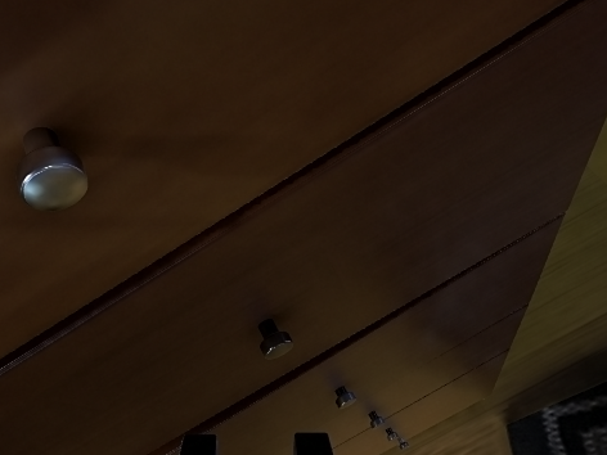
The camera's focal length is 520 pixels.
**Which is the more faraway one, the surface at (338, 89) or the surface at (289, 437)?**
surface at (289, 437)

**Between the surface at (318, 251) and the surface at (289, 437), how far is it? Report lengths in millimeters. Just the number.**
291

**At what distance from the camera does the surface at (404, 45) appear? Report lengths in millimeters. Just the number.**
149

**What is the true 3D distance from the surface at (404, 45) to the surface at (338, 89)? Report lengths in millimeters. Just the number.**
20

